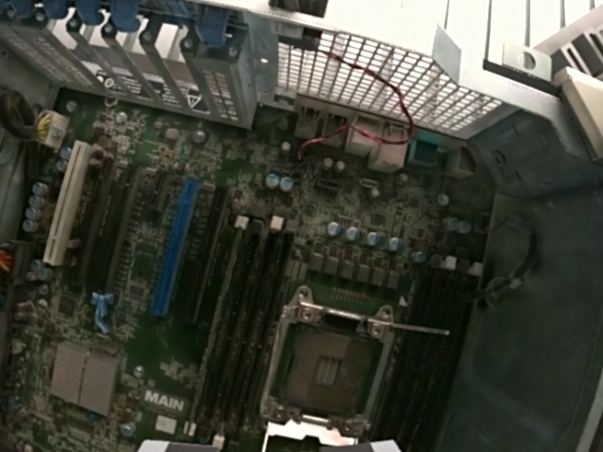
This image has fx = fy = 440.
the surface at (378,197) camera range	28.8 centimetres.
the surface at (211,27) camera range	16.6 centimetres.
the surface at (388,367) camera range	28.5 centimetres.
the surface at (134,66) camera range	21.0 centimetres.
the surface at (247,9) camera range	13.6 centimetres.
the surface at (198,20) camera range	16.4 centimetres.
